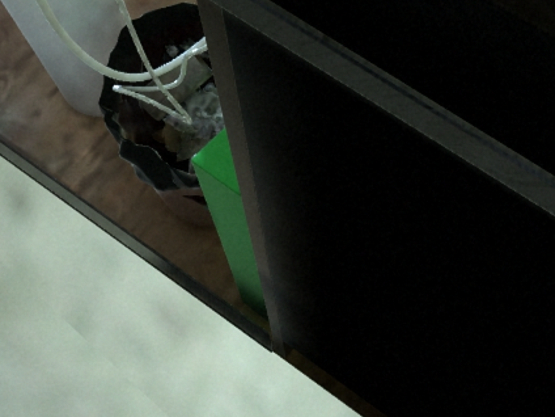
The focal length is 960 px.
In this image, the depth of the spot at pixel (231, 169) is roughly 33.0 inches.
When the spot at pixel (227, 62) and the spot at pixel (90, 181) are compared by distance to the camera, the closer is the spot at pixel (227, 62).
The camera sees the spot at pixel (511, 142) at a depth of 14.0 inches.
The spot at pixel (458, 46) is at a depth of 12.7 inches.
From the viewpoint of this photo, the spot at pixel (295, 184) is 22.8 inches away.
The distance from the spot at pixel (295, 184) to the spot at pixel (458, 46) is 10.5 inches.
